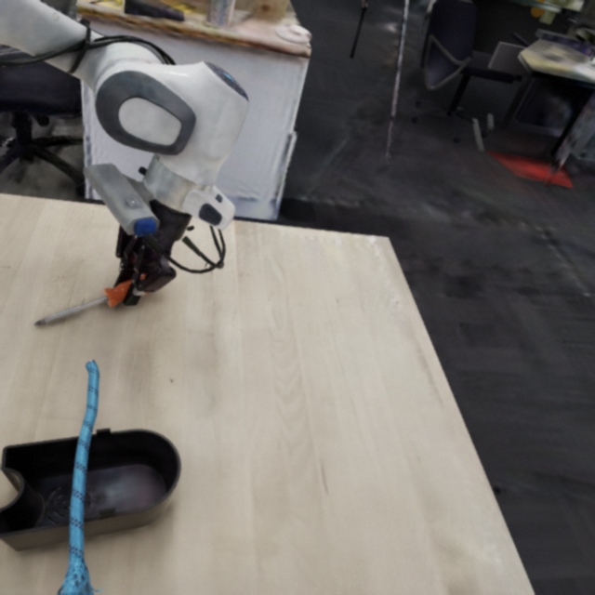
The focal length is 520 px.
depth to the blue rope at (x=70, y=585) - 0.5 m
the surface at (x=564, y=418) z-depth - 2.0 m
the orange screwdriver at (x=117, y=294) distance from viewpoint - 0.8 m
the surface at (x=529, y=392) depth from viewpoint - 2.1 m
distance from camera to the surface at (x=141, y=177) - 2.2 m
